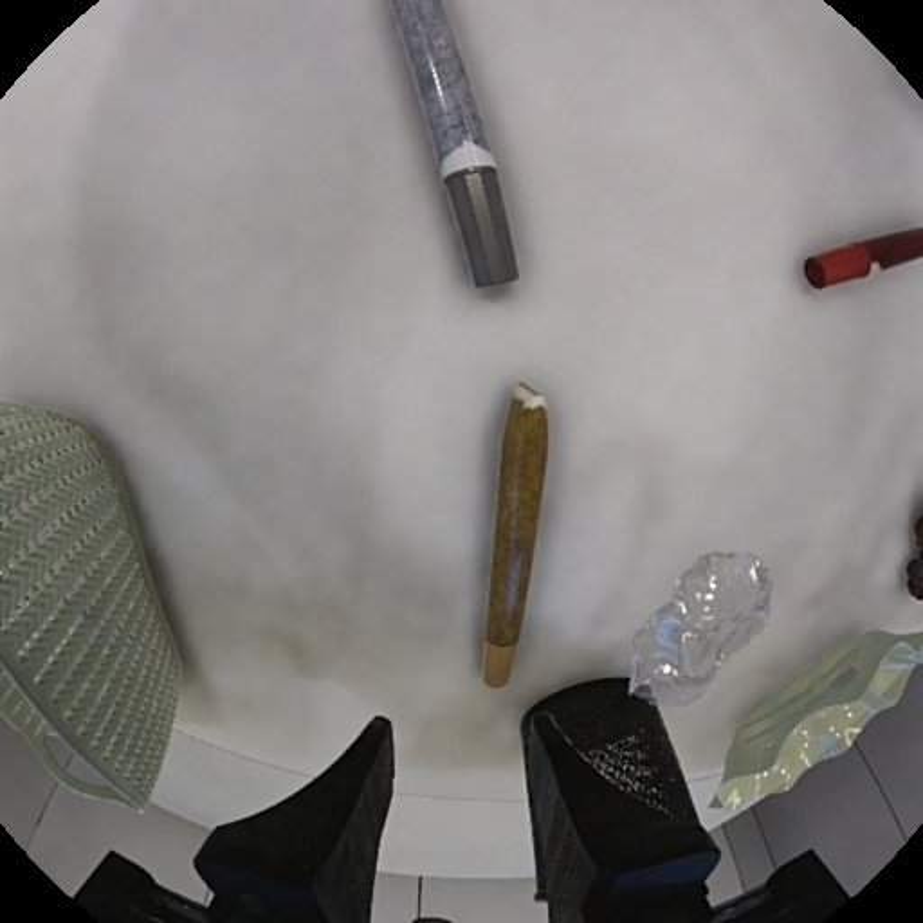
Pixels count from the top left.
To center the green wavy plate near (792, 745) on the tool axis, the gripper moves 0.317 meters to the right and 0.190 meters down.
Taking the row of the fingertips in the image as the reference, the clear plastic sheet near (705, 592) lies above it.
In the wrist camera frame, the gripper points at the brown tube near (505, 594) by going up.
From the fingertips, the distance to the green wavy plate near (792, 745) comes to 0.385 meters.
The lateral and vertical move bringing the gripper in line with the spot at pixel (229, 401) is 0.077 meters to the left and 0.107 meters up.
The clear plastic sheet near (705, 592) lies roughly 0.107 meters from the fingertips.
